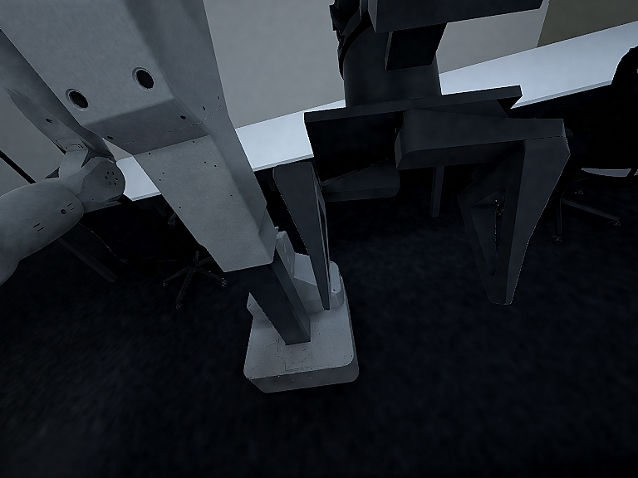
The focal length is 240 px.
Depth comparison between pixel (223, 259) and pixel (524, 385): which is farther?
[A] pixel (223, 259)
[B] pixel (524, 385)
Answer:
B
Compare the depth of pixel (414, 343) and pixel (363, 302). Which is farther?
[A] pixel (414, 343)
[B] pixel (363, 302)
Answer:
B
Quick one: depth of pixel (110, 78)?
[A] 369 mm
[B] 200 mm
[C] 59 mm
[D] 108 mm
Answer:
A
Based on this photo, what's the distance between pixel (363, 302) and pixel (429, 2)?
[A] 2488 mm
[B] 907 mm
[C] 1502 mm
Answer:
C
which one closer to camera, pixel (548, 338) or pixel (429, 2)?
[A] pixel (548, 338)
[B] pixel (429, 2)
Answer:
B
